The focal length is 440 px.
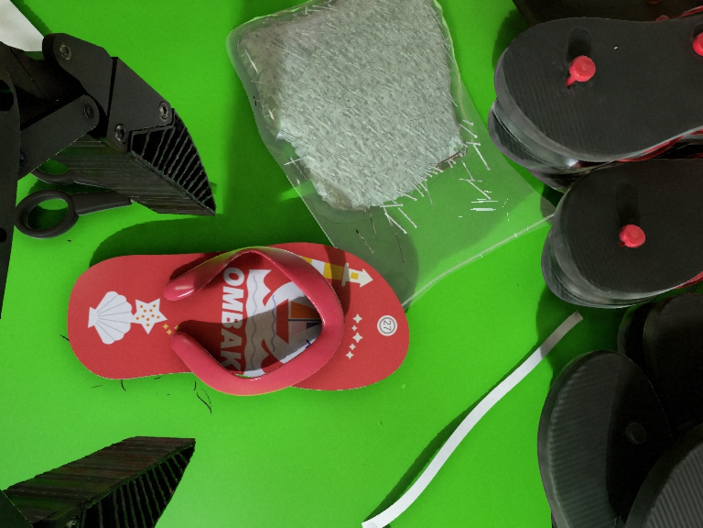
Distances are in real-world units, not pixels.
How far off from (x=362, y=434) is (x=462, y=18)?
289 millimetres

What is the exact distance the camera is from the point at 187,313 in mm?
225

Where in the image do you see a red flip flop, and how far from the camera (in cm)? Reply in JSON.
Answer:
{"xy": [167, 326], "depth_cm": 22.3}

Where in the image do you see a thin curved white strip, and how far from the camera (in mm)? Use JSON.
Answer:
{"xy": [567, 324], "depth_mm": 291}

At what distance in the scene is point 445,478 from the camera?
0.861 feet

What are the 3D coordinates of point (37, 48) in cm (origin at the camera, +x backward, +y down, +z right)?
(-23.5, -11.6, -16.8)

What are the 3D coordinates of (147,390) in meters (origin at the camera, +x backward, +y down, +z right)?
(-0.230, 0.067, -0.107)

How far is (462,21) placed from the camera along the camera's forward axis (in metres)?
0.311

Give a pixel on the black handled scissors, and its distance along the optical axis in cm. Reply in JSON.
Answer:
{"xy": [29, 202], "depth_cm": 22.1}

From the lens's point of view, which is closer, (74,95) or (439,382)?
(74,95)

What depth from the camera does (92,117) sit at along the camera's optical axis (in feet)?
0.358

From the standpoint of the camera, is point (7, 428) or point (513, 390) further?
point (513, 390)

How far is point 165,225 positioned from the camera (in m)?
0.243

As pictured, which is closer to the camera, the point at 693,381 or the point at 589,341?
the point at 693,381

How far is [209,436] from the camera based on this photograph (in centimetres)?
23.4

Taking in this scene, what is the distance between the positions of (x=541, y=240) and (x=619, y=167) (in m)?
0.070

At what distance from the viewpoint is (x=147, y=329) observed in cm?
22.1

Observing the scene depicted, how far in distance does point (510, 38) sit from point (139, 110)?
288 mm

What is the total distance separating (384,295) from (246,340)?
7.7 cm

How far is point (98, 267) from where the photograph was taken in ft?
0.724
